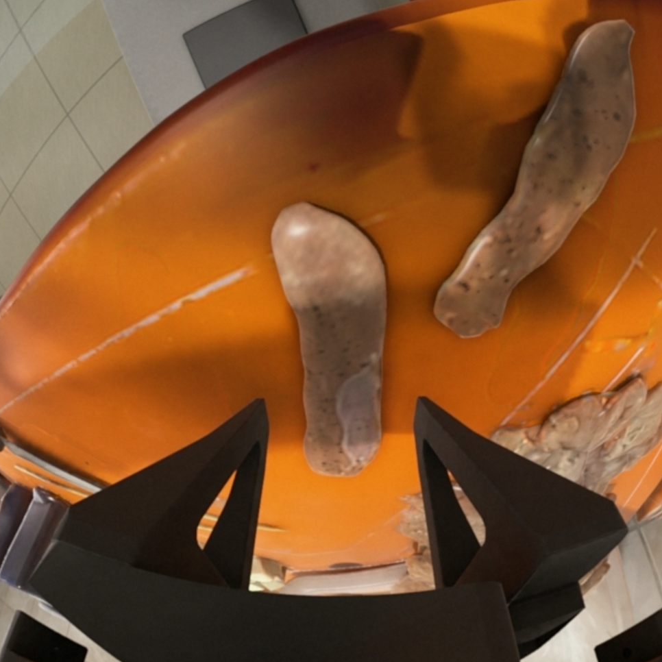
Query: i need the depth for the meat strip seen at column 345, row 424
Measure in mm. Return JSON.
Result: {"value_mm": 135}
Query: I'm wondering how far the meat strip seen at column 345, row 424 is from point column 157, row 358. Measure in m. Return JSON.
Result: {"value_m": 0.080}
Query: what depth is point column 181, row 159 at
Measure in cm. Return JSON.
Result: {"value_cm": 8.1}
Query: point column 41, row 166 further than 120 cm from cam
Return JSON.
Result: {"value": false}
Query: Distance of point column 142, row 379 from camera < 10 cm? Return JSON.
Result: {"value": false}
